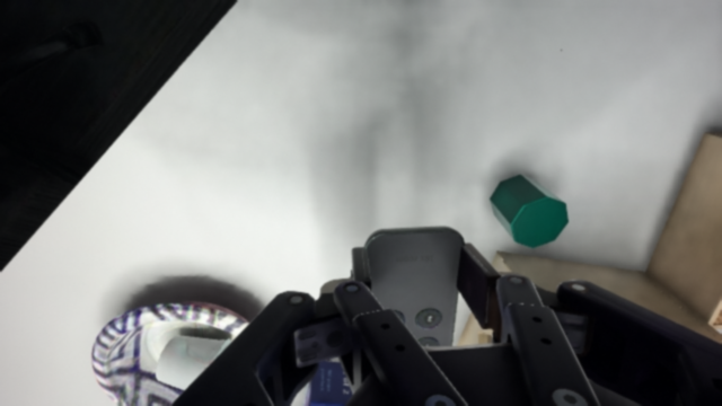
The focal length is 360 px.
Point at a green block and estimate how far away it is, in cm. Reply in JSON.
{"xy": [534, 204], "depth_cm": 23.4}
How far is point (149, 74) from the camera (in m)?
0.949
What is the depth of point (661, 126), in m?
0.256
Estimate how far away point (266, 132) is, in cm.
24.5
